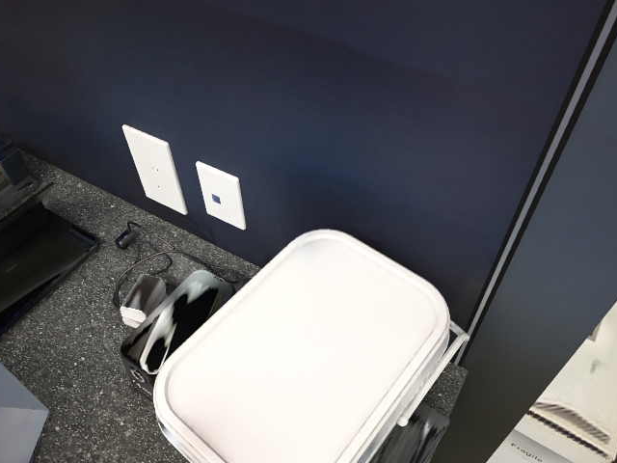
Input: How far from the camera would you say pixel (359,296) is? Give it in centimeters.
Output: 50 cm
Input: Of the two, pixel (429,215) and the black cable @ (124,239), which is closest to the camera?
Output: pixel (429,215)
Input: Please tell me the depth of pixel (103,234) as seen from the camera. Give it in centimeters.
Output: 87 cm
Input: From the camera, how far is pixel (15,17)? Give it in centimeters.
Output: 71 cm
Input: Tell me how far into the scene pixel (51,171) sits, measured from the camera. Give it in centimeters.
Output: 98 cm
